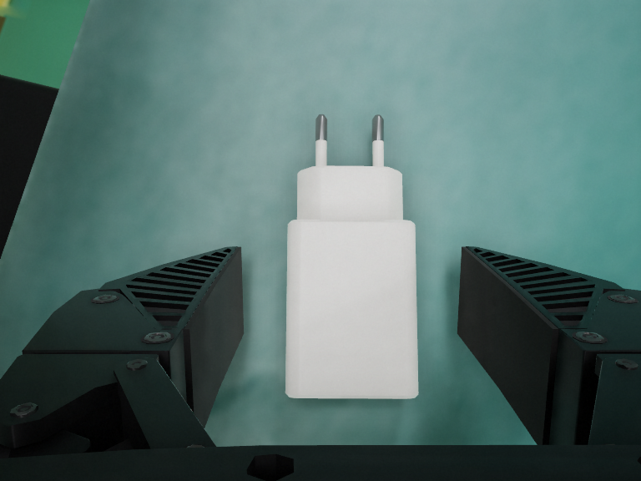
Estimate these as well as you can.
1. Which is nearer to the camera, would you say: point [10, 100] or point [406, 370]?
point [406, 370]
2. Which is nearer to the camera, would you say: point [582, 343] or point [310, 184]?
point [582, 343]
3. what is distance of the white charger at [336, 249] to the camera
16.2 cm
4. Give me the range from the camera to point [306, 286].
16.1 cm
